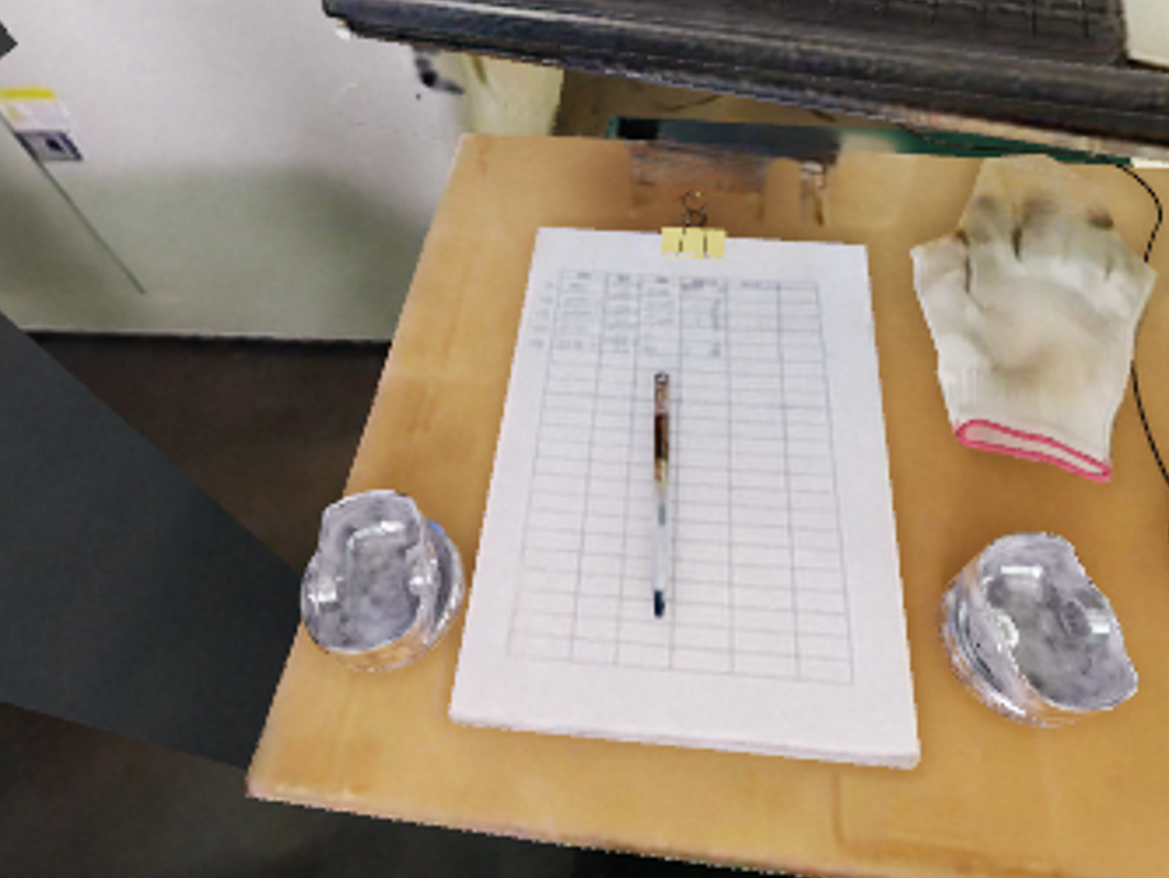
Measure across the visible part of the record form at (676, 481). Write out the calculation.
Real span ≈ 21.3 cm
Edges: (494, 464), (892, 503)
Apparent span = √((892 - 494)² + (503 - 464)²) = 400 px
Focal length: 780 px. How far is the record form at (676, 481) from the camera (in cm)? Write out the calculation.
Distance from the camera = focal length · real span / apparent span = 780 · 21.3 / 400 = 41.5 cm
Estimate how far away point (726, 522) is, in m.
0.406
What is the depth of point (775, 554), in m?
0.396
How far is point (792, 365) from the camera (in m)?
0.458
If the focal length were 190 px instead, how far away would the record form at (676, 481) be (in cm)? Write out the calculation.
Distance from the camera = focal length · real span / apparent span = 190 · 21.3 / 400 = 10.1 cm
